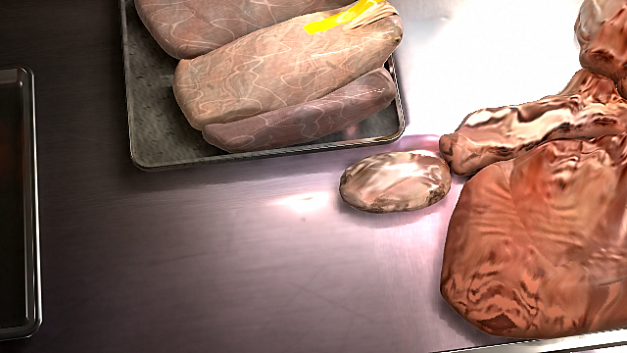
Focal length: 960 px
1. camera to the raw meat slab at (x=295, y=117) distance pls
A) 1.62m
B) 2.36m
C) 5.00m
D) 3.43m
A) 1.62m
2. Please report the distance between the lens and the spot at (x=602, y=85).
A) 3.40m
B) 1.70m
B) 1.70m
3. Work out how far the spot at (x=574, y=11) is from the camera's viewpoint.
A) 5.59m
B) 1.82m
C) 3.84m
D) 2.64m
B) 1.82m
4. Is the spot at (x=468, y=261) less than 0.93m from the camera?
A) Yes
B) No
B) No
5. In this photo, does the spot at (x=355, y=279) lie less than 2.6m from the point the shot was taken from?
A) Yes
B) No
A) Yes
6. Estimate how far from the lens the spot at (x=439, y=161) is.
A) 2.74m
B) 4.53m
C) 7.49m
D) 1.66m
D) 1.66m
7. Guess how far the spot at (x=132, y=337) is from the lens.
A) 1.57m
B) 0.93m
C) 0.55m
A) 1.57m
